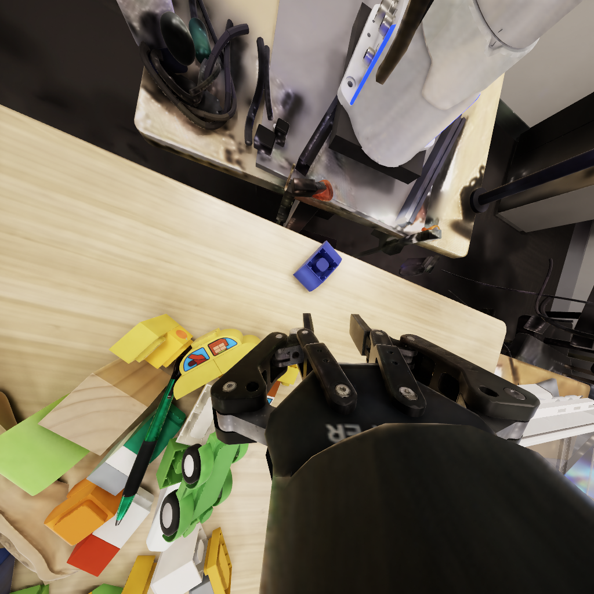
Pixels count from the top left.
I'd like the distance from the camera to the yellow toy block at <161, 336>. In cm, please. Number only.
16.0
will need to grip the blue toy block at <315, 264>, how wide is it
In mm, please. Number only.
34
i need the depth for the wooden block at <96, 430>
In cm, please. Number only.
14.2
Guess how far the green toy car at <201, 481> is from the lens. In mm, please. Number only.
155
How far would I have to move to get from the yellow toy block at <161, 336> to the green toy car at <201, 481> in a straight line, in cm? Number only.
13.6
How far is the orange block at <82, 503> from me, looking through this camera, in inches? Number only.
6.0
